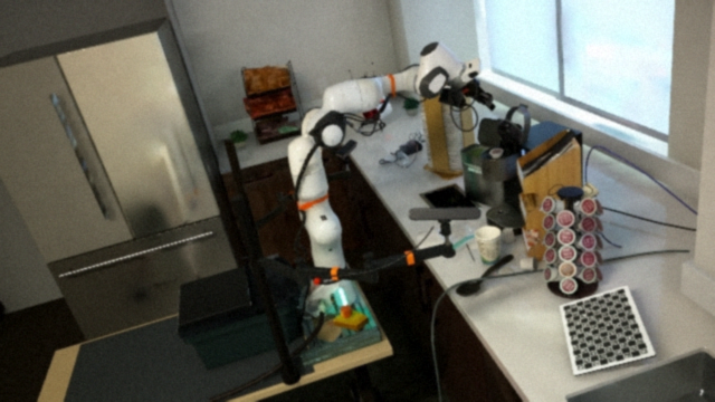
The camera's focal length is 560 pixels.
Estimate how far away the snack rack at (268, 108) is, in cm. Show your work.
Physical size ≈ 48.5 cm
Edge pixels: (264, 67), (279, 140)
Size in pixels = √((279 − 264)² + (140 − 67)²) = 75 px
Distance = focal length × physical size / size in pixels = 560 × 48.5 / 75 = 362.1 cm
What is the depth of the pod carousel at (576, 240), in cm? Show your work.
Physical size ≈ 17.0 cm
Edge pixels: (541, 243), (600, 239)
Size in pixels = √((600 − 541)² + (243 − 239)²) = 59 px
Distance = focal length × physical size / size in pixels = 560 × 17.0 / 59 = 161.4 cm
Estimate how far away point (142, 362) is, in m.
2.03
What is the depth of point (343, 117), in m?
1.74
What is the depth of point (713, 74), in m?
1.35
